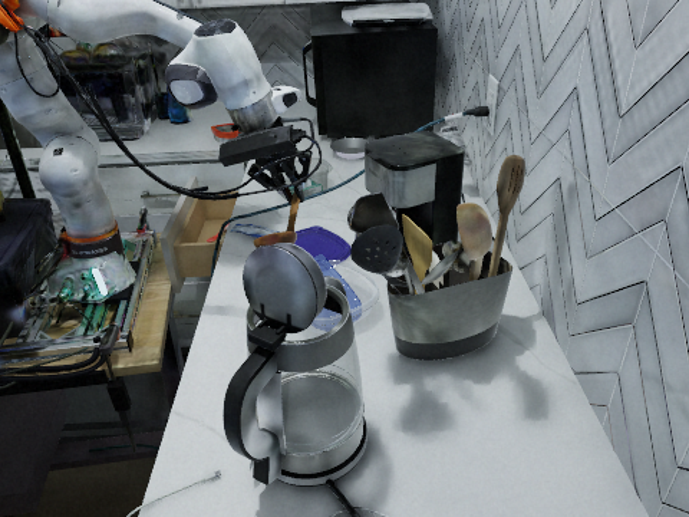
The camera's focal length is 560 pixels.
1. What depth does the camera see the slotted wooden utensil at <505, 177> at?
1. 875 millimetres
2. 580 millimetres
1.
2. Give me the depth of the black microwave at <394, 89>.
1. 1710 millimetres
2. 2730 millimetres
1.
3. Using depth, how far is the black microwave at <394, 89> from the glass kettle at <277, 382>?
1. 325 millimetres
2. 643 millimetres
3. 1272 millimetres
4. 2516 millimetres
3.
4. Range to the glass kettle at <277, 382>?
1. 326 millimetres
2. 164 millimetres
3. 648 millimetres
3.
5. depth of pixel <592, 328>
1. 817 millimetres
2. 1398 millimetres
1.
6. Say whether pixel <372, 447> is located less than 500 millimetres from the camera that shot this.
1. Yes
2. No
2.
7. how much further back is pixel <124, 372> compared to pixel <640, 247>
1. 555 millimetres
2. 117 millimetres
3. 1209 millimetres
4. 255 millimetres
1.
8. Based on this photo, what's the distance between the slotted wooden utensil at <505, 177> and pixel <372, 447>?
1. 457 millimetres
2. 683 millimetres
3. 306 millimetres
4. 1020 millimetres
1.
